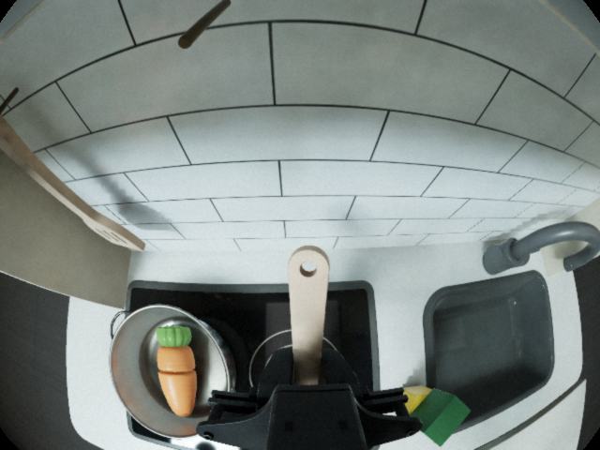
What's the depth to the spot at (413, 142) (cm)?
I'd estimate 11.4 centimeters.

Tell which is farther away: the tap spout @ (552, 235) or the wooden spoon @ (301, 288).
The tap spout.

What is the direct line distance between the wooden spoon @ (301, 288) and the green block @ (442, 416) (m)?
The distance is about 0.159 meters.

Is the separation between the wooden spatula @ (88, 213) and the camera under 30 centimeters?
Yes

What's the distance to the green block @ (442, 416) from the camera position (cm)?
Around 12.7 centimeters.

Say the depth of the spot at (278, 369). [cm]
The spot at (278, 369) sits about 11.5 centimeters away.

